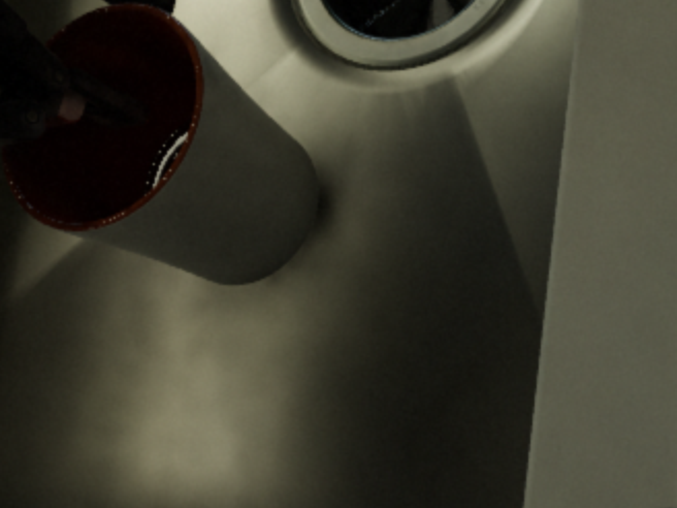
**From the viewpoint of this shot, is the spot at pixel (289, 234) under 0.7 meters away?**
Yes

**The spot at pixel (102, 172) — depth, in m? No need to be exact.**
0.47 meters

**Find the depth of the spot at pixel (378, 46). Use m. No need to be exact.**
0.50 meters

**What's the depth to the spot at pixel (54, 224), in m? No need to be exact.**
0.41 meters

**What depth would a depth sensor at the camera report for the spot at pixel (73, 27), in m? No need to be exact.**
0.43 meters

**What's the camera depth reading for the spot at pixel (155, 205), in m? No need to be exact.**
0.40 meters

